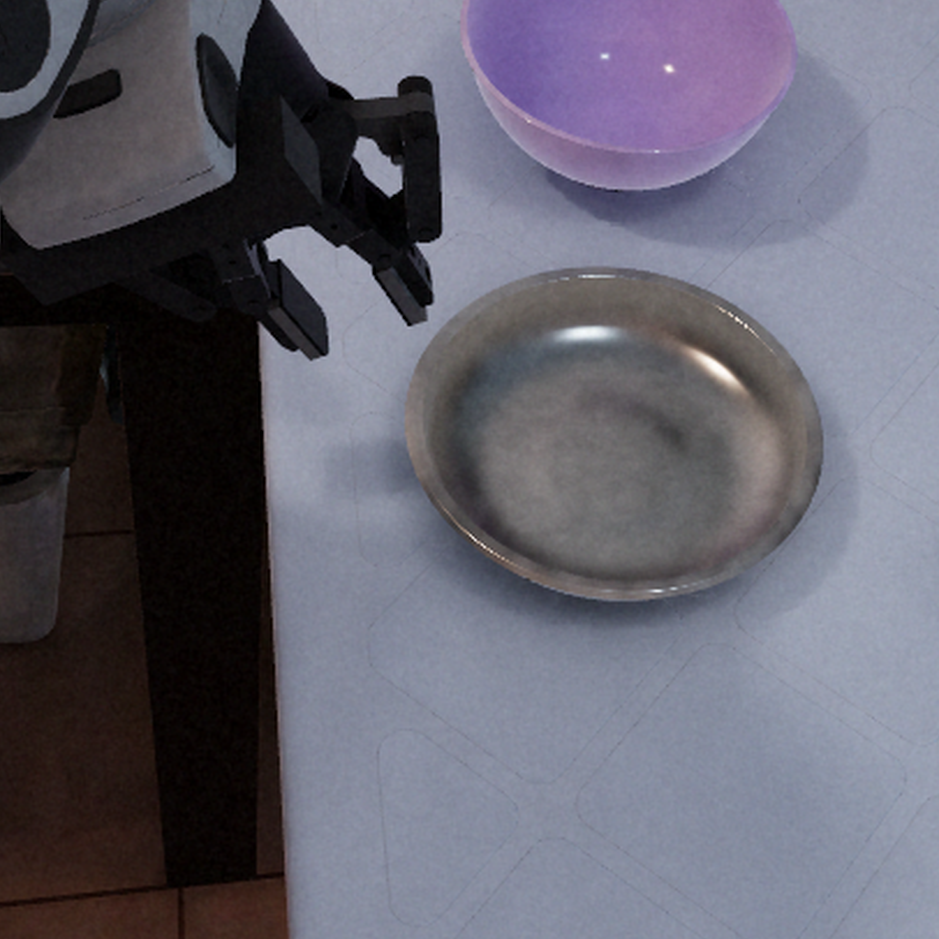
27 cm of clearance, enough for the silver metal plate? Yes or no?

yes

I'd like the distance from the camera to the purple bowl.

101.3 cm

Depth estimate for the silver metal plate, please.

88.7 cm

